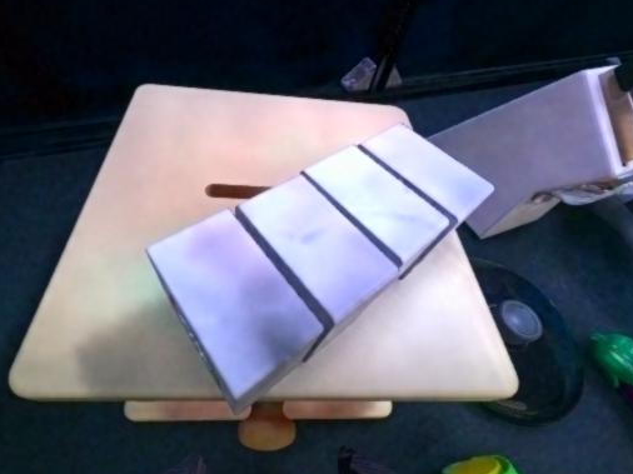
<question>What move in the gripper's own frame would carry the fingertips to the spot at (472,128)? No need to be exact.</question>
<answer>Move 16 centimetres right, 17 centimetres up and 13 centimetres forward.</answer>
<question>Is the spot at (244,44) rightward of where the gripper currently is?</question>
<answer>No</answer>
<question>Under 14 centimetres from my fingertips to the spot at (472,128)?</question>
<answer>No</answer>
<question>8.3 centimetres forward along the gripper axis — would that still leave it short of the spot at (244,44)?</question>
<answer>Yes</answer>
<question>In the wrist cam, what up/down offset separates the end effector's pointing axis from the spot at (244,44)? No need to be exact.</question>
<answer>A correction of 26 centimetres up.</answer>
